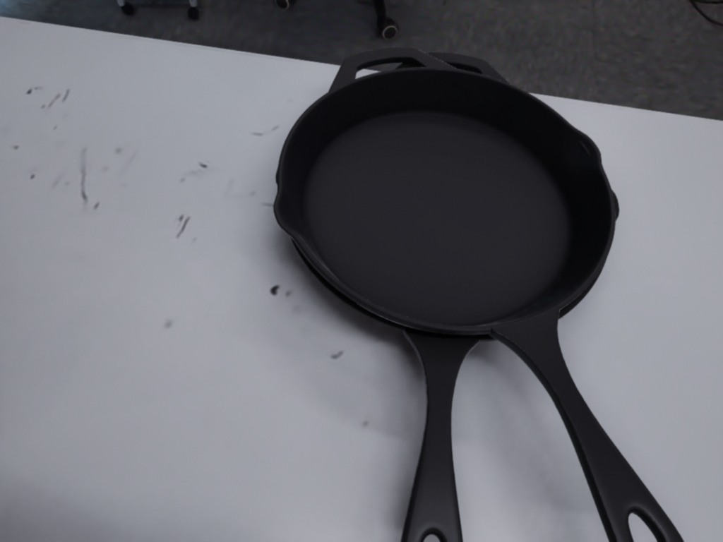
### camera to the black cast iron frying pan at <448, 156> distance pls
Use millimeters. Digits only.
388

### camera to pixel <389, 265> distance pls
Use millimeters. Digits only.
334

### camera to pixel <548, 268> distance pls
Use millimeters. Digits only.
343

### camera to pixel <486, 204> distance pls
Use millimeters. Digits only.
367

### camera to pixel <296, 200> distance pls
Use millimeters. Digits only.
339

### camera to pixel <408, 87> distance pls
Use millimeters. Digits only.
394

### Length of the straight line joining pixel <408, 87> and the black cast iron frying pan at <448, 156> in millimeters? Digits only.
63

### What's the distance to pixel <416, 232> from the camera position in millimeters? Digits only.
349

